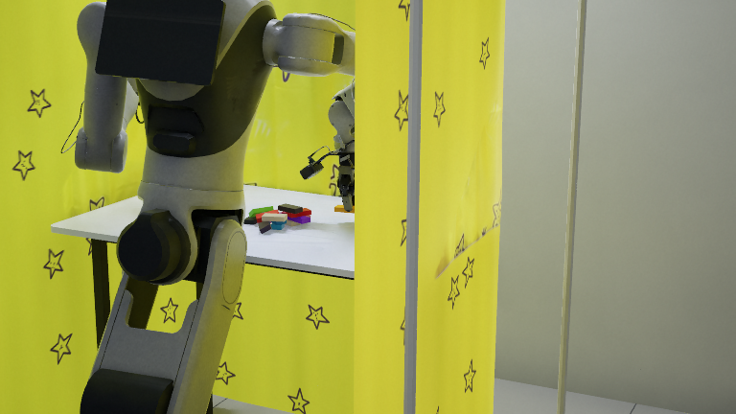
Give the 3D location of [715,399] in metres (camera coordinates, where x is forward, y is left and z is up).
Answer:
(3.539, -1.078, -0.596)

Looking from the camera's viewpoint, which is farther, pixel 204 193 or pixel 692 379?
pixel 692 379

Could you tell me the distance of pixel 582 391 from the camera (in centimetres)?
372.4

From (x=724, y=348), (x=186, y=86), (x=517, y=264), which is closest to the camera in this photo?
(x=186, y=86)

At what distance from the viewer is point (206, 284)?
2.410 metres

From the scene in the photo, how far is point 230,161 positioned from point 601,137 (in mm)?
1478

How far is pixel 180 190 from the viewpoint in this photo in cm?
239.4

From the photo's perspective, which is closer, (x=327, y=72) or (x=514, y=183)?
(x=327, y=72)

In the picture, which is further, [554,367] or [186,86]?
[554,367]

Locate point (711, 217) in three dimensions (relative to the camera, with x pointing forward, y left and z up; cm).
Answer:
(341.9, -103.0, -3.0)

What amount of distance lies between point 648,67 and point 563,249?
63.8 centimetres

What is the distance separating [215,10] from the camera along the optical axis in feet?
7.429

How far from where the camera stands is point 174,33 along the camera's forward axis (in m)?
2.290

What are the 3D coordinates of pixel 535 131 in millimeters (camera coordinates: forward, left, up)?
(3594, -527, 237)

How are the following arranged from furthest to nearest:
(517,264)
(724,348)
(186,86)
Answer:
(517,264), (724,348), (186,86)

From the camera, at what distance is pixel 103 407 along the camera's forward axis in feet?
7.603

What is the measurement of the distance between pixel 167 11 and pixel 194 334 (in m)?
0.666

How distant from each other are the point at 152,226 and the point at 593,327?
1.806 metres

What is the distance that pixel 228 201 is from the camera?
243.7cm

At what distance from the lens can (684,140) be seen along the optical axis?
3.402 metres

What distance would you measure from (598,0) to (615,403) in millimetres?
1275

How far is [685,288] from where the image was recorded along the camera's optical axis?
3501 millimetres

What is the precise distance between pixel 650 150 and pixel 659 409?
0.830 metres
